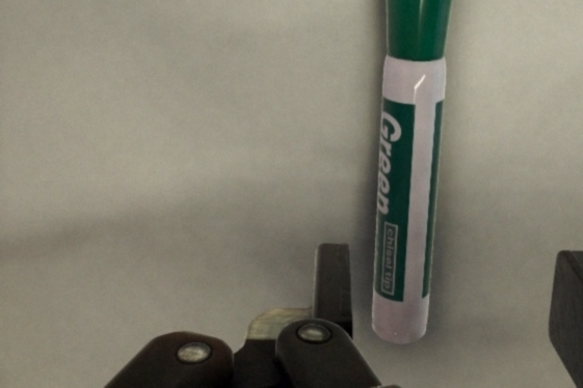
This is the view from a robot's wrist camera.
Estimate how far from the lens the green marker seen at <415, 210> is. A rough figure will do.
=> Roughly 9 in.
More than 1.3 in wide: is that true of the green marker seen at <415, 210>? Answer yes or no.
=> No
